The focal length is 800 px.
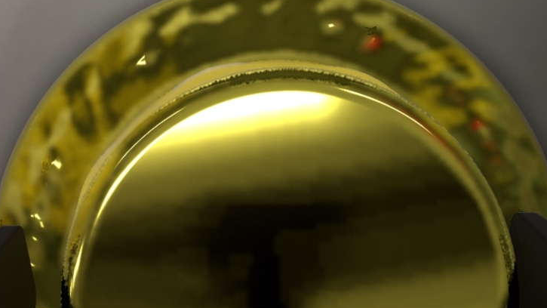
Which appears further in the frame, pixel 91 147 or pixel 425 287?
pixel 91 147

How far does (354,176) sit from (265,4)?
0.07 metres

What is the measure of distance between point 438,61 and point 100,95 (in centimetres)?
6.0

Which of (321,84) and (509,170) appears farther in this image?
(509,170)

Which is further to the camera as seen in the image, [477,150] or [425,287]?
[477,150]

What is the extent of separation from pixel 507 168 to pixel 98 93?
2.83 inches

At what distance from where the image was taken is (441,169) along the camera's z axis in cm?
8.6

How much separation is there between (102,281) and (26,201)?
59 millimetres

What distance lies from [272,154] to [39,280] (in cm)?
6.8

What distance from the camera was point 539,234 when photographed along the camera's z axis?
0.10m

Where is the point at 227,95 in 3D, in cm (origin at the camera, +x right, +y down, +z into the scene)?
(-0.5, -0.6, 8.6)

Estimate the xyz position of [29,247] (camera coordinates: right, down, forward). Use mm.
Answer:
(-42, 16, 137)

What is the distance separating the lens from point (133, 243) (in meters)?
0.08

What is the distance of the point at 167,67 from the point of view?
137 millimetres

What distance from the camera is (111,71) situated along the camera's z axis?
0.459 ft

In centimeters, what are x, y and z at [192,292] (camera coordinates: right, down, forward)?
(-0.9, 1.5, 8.4)

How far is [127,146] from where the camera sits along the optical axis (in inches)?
3.37

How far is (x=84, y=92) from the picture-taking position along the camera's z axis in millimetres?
141

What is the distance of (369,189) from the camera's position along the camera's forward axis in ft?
0.28

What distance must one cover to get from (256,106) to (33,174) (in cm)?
6.7

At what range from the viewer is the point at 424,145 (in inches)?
3.38
